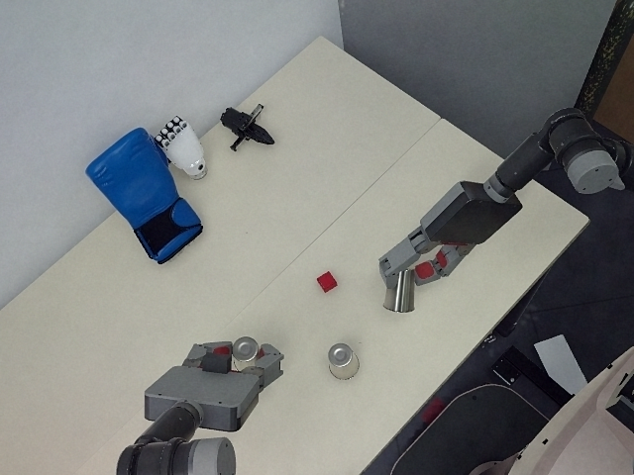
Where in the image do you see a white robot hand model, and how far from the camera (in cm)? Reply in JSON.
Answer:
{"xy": [181, 150], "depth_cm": 134.1}

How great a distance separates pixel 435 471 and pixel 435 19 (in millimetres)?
1181

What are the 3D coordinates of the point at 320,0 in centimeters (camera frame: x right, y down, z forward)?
(0.9, -58.7, 150.7)

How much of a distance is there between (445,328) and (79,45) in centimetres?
87.3

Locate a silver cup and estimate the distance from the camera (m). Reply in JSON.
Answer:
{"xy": [403, 290], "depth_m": 1.131}

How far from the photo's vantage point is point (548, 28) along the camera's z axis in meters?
1.576

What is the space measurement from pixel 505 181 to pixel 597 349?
1.204 meters

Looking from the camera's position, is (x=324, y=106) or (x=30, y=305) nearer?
(x=30, y=305)

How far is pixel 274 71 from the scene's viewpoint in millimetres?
1557

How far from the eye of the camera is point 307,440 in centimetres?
116.3

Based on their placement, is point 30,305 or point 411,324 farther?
point 30,305

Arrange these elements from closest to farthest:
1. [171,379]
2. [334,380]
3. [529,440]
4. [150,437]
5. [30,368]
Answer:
1. [150,437]
2. [171,379]
3. [334,380]
4. [30,368]
5. [529,440]

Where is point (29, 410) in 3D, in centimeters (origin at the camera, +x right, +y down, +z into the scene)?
(-59.5, 35.7, 125.8)

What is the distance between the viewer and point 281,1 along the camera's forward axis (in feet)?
4.617

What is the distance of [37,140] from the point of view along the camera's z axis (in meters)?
1.160

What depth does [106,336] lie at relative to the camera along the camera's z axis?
1.304 metres

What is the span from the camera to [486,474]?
1.306 metres

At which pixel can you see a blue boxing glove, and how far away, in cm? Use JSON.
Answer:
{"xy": [128, 180], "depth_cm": 125.1}

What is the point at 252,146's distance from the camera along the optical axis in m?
1.460

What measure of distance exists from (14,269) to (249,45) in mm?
731
